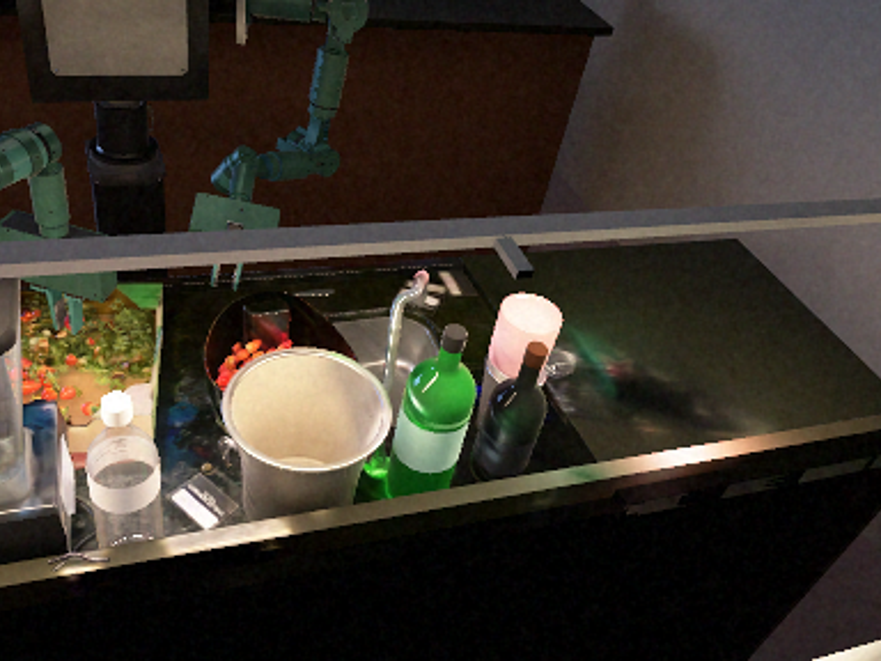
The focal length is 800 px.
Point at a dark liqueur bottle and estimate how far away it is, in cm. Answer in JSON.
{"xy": [515, 439], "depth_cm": 120.4}
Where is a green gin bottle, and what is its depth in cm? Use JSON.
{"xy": [439, 409], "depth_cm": 107.6}
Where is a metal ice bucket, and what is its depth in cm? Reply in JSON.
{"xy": [336, 409], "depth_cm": 119.2}
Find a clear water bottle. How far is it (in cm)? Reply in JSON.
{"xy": [115, 510], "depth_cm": 95.9}
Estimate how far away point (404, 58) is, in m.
2.639
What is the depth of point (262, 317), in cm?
142.3
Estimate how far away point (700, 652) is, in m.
2.020
